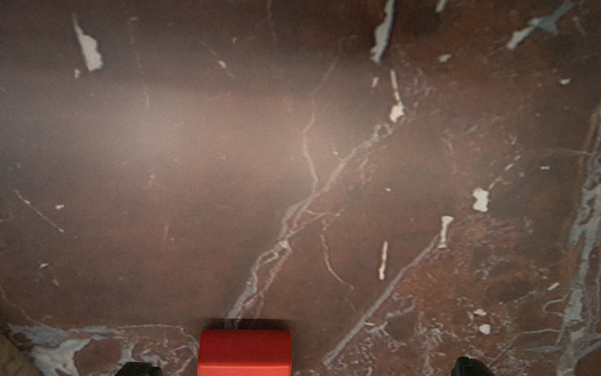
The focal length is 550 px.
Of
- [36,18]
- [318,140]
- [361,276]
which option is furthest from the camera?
[361,276]

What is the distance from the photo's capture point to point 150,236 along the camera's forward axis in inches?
6.64

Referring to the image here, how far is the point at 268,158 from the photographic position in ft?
0.515

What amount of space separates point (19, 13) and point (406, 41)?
0.095 m

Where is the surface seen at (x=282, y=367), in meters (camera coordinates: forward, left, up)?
(0.180, 0.006, -0.058)

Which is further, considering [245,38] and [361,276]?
[361,276]

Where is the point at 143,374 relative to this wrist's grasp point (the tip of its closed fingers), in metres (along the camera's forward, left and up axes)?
(-0.011, 0.026, 0.006)

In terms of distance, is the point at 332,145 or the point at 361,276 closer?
the point at 332,145

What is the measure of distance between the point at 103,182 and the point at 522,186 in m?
0.123

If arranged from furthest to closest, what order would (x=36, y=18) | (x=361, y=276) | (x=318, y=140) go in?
(x=361, y=276) → (x=318, y=140) → (x=36, y=18)

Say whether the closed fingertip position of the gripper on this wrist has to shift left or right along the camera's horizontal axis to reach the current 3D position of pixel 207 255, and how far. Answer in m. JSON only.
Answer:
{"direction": "left", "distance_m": 0.030}

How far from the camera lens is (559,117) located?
15.5cm

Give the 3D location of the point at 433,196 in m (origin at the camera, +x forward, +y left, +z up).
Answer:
(0.166, -0.040, -0.002)

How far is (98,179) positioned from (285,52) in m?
0.065

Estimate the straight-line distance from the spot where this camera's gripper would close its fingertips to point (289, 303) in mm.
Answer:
87

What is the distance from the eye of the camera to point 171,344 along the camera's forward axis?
193 mm

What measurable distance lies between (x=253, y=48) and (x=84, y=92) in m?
0.046

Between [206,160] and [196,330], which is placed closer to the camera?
[206,160]

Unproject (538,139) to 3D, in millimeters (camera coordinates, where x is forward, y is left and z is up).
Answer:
(158, -68, 14)

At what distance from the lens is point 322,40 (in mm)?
140

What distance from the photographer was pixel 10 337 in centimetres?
18.7

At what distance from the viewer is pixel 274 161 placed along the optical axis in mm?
158

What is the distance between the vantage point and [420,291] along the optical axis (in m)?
0.186

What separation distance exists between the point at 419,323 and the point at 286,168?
78mm

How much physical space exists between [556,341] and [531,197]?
0.218 ft

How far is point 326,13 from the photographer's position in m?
0.137

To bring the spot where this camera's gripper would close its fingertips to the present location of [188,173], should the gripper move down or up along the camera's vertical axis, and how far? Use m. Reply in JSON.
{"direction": "up", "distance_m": 0.040}
